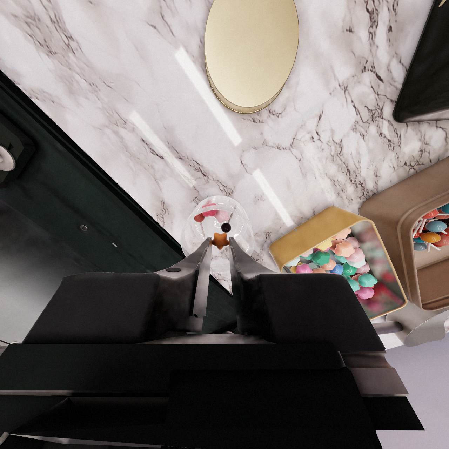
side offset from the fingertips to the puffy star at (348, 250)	Right 176 mm
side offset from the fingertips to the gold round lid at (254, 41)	Right 31 mm
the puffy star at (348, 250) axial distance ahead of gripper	7 mm
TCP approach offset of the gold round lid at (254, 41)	115 mm
